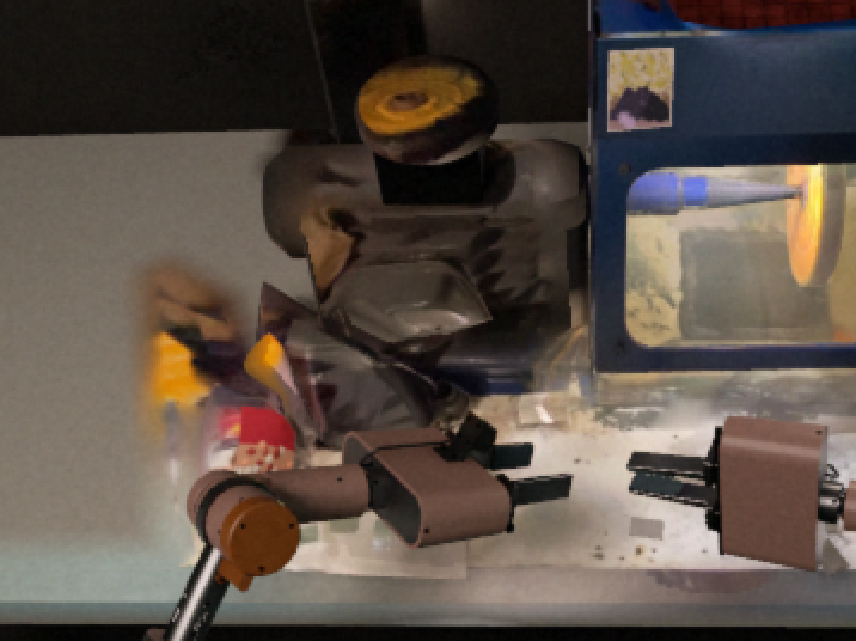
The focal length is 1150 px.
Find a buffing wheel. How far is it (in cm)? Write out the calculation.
Location: (410, 116)
Edge pixels: (353, 110), (499, 110)
Size in the image = 499 - 353 = 146 px
True size ≈ 13.6 cm
Distance from the camera = focal length * true size / size in the image = 1150 * 13.6 / 146 = 107.1 cm
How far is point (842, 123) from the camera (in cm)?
94.9
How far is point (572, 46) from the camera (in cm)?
142.3
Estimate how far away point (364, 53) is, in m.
1.379
